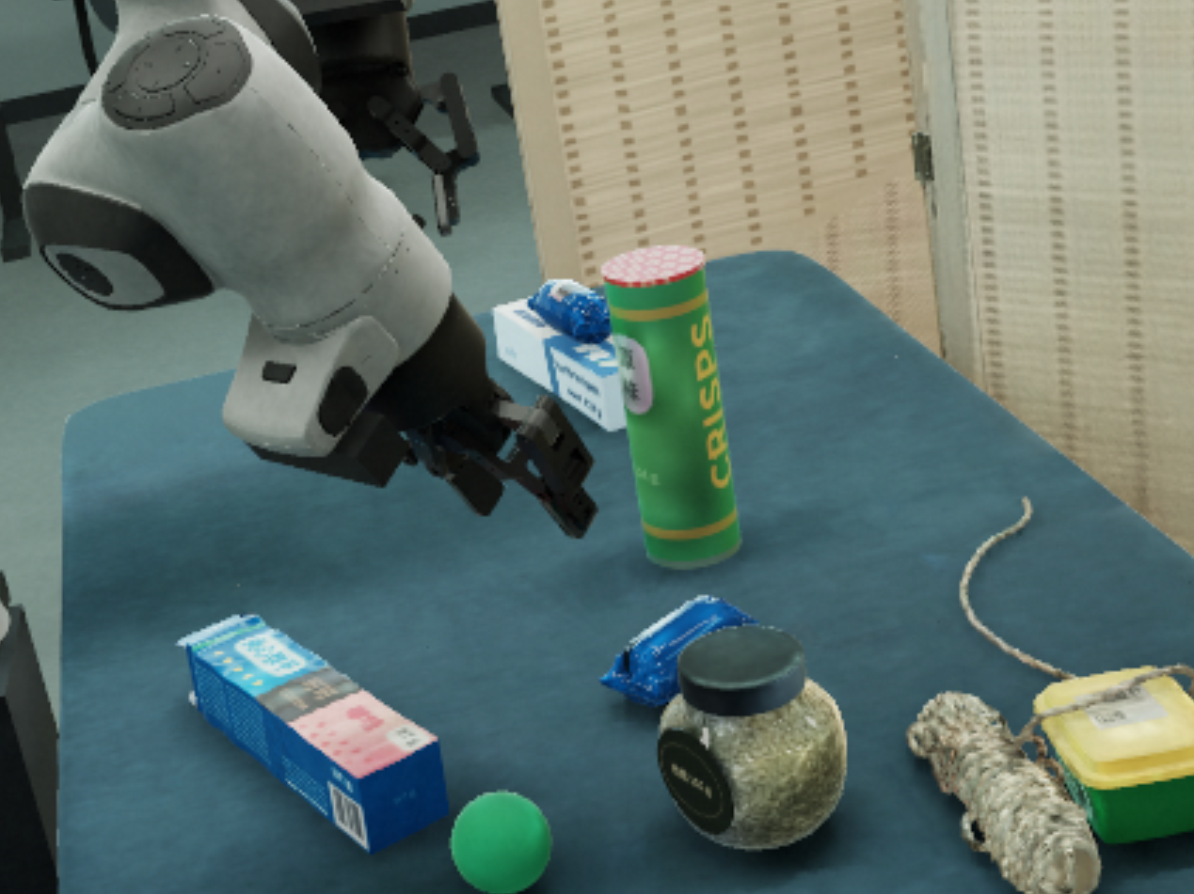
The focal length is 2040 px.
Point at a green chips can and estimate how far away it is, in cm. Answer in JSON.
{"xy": [684, 483], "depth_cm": 133.2}
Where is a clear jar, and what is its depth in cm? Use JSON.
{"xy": [805, 745], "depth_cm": 101.8}
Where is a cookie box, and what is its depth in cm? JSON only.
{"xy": [303, 726], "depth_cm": 115.2}
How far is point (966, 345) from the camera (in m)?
1.788
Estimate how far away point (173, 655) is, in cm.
136.8
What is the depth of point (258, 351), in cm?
97.6
